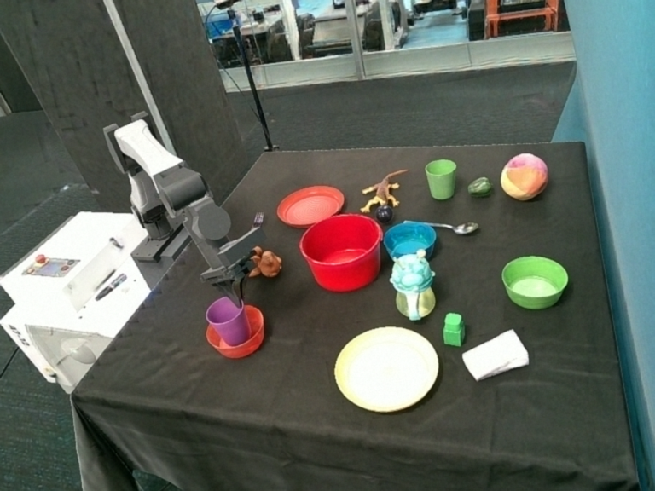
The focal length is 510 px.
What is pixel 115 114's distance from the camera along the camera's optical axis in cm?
228.2

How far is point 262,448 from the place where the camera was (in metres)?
0.903

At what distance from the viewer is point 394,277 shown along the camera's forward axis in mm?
954

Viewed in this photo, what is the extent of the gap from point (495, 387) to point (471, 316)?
16.4 centimetres

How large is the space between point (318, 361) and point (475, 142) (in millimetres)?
1993

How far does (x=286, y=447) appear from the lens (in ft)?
2.873

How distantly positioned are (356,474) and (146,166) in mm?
674

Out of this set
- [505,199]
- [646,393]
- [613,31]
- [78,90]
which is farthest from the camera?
[78,90]

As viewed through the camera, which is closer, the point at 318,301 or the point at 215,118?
the point at 318,301

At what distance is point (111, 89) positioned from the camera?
2.201 m

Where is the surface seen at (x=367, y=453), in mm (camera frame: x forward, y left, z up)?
(814, -64, -336)

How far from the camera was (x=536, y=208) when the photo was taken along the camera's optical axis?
3.904 feet

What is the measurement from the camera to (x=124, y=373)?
40.77 inches

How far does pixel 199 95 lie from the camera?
2.483 metres

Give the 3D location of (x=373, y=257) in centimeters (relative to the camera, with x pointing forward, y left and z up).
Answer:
(106.0, -9.6, -2.4)

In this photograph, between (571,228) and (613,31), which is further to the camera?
(571,228)

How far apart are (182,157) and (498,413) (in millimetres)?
1961
